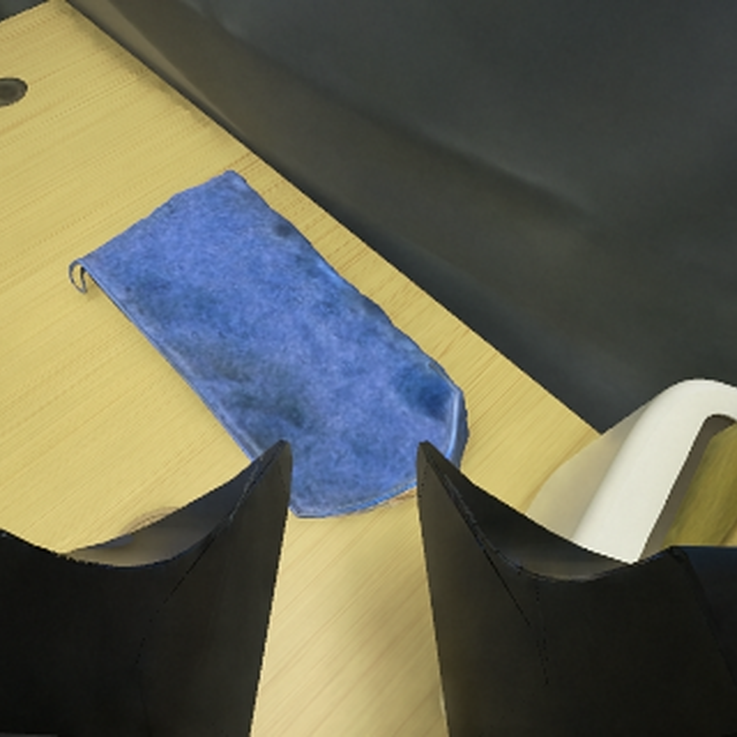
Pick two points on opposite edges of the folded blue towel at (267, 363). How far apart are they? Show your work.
Real size: about 16.8 cm
Edge pixels: (214, 415), (351, 283)
Apparent size = sqrt((351 - 214)^2 + (415 - 283)^2) = 190 px
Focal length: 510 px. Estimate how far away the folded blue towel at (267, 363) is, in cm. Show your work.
Distance = focal length * real size / apparent size = 510 * 16.8 / 190 = 45.1 cm
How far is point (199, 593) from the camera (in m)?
0.07
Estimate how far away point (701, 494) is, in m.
0.24
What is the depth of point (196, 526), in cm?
8.4
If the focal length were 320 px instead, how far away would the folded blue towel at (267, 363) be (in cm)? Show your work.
Distance = focal length * real size / apparent size = 320 * 16.8 / 190 = 28.3 cm
